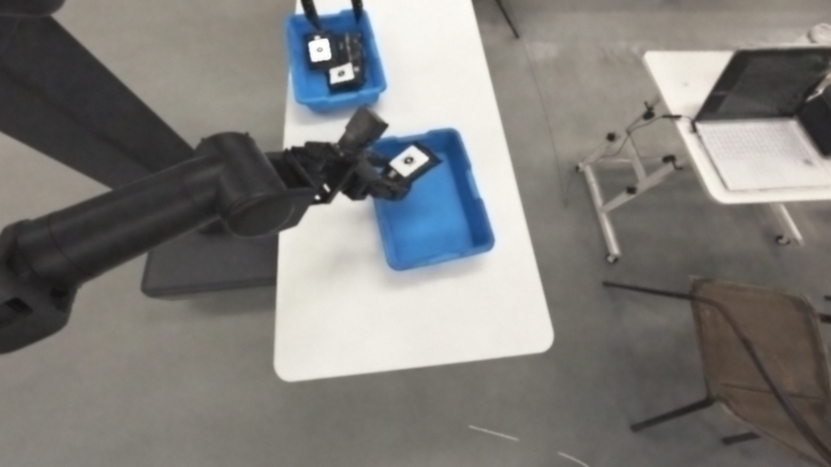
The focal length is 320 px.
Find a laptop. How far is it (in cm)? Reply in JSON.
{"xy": [757, 145], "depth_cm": 99.6}
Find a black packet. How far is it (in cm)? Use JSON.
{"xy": [414, 157], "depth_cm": 67.2}
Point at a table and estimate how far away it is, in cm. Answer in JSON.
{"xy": [688, 80], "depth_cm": 111.1}
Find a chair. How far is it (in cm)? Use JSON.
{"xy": [784, 356], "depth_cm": 104.0}
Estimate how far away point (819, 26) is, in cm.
99.6
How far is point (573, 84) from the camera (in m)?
2.004
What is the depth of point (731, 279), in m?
1.558
